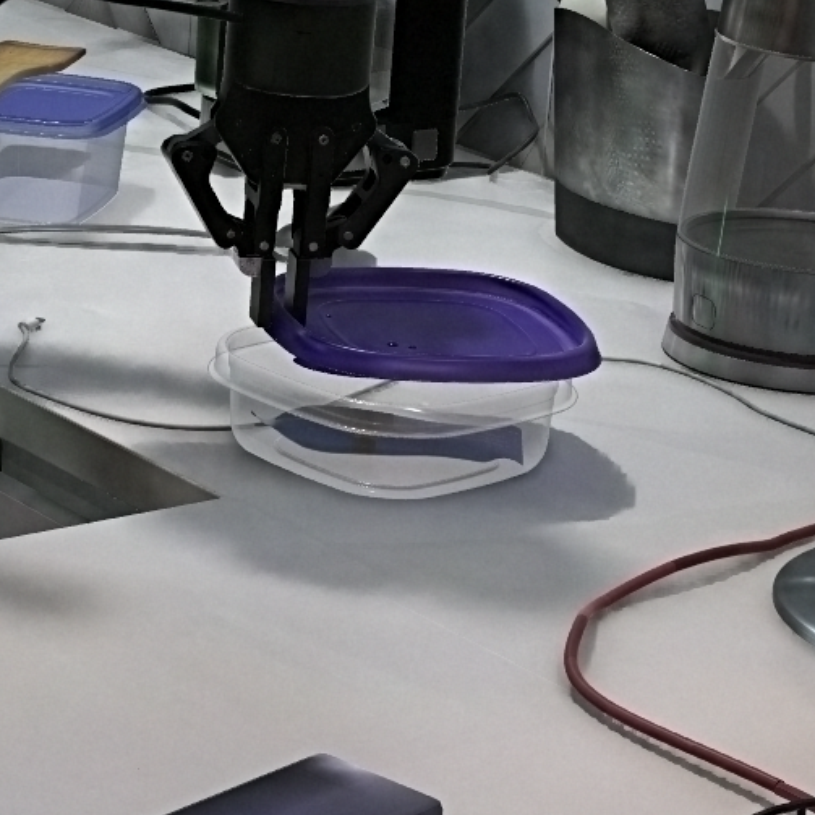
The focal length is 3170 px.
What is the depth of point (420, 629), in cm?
143.8
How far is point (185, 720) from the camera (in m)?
1.32
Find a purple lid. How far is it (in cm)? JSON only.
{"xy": [399, 302], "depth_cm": 170.4}
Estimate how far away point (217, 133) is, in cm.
159.1
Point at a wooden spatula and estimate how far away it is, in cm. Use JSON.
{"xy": [17, 62], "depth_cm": 216.7}
